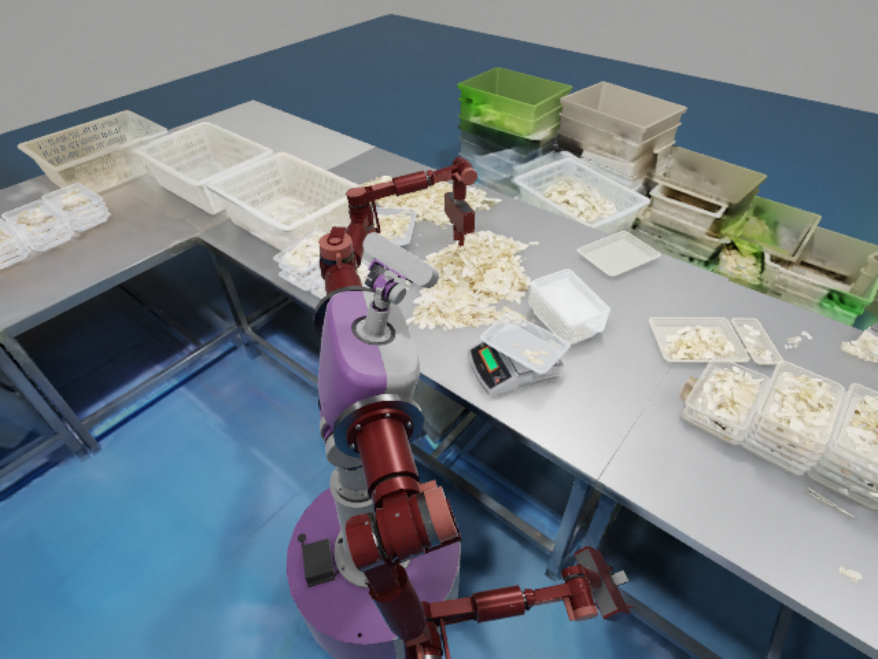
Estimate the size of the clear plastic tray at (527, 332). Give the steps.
True span ≈ 23.7 cm
Opposite edges: (492, 324), (558, 360)
Span in the image = √((558 - 492)² + (360 - 324)²) = 75 px
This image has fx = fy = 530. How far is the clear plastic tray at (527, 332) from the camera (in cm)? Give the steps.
Distance = focal length · true span / span in the image = 530 · 23.7 / 75 = 167.5 cm
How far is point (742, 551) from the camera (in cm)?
125.8
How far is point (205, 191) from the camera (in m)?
2.272
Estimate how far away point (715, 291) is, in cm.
195.5
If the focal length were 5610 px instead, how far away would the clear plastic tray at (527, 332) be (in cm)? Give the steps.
Distance = focal length · true span / span in the image = 5610 · 23.7 / 75 = 1772.8 cm
